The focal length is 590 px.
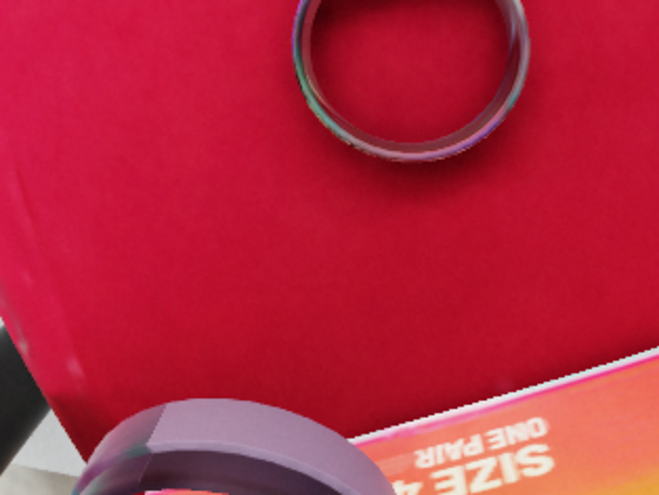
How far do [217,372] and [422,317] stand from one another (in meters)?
0.085

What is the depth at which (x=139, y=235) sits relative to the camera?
8.41 inches

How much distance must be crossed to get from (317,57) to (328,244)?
65 mm

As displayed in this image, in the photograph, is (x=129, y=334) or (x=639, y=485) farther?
(x=129, y=334)

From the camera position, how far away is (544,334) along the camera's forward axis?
214mm

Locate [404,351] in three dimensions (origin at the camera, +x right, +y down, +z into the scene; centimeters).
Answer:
(2.8, 4.0, 22.1)

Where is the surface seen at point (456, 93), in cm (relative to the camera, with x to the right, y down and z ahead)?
(4.2, -5.2, 18.8)

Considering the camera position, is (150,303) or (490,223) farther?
(150,303)

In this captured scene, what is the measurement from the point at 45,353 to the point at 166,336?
0.062m

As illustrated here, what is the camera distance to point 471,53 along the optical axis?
183mm

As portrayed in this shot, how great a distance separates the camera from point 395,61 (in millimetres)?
186

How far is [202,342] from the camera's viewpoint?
0.226 meters

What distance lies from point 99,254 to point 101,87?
0.064 m

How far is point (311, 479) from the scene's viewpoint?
94 millimetres

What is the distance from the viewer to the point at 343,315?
0.218 meters

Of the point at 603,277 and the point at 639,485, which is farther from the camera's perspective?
the point at 603,277

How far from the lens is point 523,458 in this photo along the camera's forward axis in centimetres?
18.2
